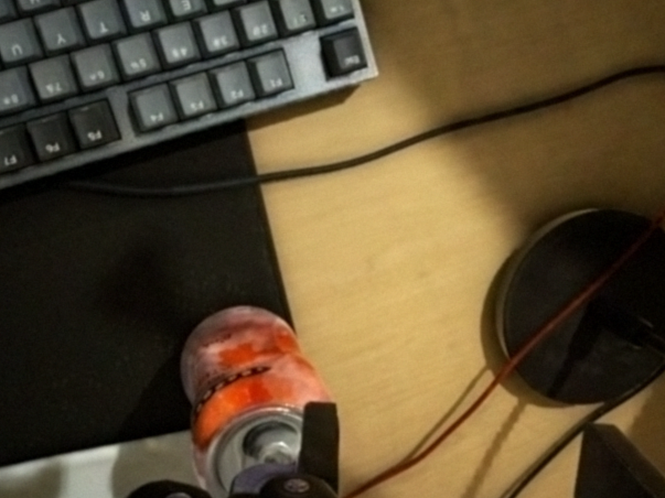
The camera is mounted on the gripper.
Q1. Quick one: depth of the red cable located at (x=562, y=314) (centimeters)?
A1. I'd say 40.4 cm.

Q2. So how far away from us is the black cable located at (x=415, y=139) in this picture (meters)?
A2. 0.383 m.

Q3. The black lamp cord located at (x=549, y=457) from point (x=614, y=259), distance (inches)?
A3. Roughly 5.3 in.

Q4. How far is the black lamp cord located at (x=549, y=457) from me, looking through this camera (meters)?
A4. Estimated at 0.444 m.

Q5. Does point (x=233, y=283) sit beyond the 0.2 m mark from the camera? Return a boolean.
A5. True

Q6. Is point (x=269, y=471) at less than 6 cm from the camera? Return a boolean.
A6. False

